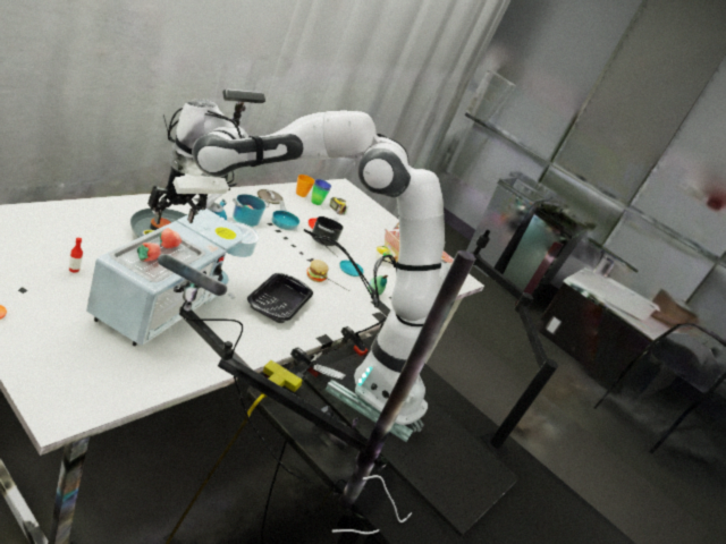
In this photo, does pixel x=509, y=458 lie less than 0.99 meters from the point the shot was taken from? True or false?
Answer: False.
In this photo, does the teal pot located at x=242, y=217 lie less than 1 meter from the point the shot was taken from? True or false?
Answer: False.
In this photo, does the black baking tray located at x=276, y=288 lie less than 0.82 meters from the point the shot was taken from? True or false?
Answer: False.
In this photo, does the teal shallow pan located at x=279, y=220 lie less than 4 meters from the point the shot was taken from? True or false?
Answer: True.
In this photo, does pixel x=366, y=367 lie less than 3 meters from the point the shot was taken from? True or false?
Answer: True.
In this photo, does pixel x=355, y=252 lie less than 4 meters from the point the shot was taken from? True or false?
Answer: True.
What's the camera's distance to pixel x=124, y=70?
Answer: 2.19 meters.
